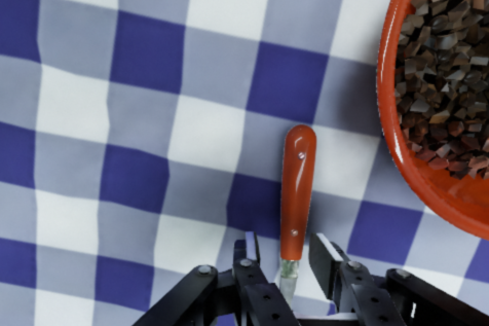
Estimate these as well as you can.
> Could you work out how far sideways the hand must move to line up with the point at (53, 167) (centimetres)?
15.3 to the left
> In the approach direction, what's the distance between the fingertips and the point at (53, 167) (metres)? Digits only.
0.022
